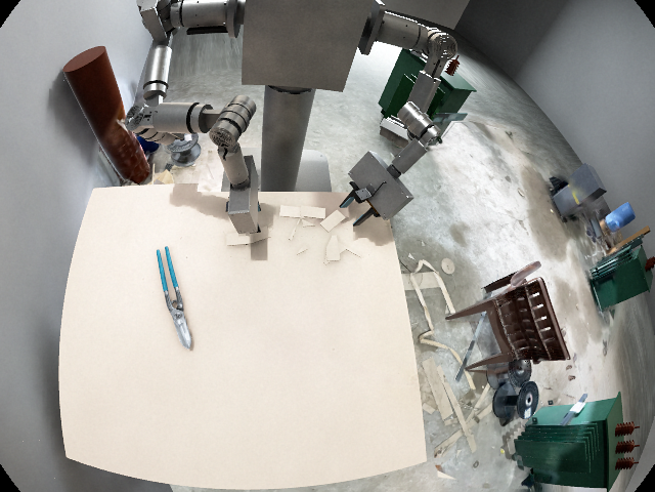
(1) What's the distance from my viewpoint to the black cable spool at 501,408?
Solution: about 54.5 inches
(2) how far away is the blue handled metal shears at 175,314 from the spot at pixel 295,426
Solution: about 15.1 inches
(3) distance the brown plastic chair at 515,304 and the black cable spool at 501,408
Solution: about 36.7 inches
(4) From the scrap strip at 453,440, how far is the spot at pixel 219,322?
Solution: about 63.3 inches
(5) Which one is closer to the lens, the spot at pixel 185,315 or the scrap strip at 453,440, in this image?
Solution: the spot at pixel 185,315
